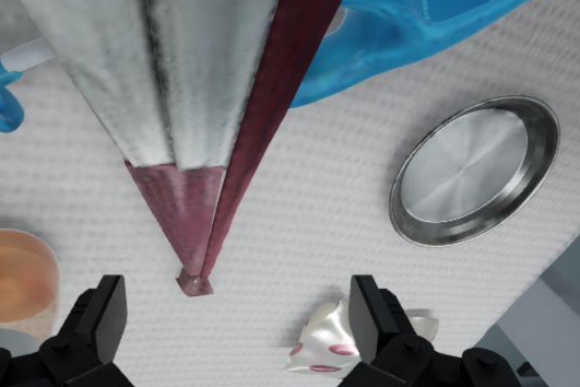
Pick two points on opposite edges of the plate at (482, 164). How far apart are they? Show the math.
True span ≈ 14.1 cm
Opposite edges: (395, 230), (553, 111)
Span in pixels = sqrt((553 - 395)^2 + (230 - 111)^2) = 198 px
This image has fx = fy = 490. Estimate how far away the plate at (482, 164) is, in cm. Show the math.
Distance = focal length * true span / span in pixels = 490 * 14.1 / 198 = 34.9 cm
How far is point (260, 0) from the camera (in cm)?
19.5
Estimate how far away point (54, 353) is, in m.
0.136
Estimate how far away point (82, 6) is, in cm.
19.1
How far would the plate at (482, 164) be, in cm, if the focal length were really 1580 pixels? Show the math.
Distance = focal length * true span / span in pixels = 1580 * 14.1 / 198 = 112.5 cm
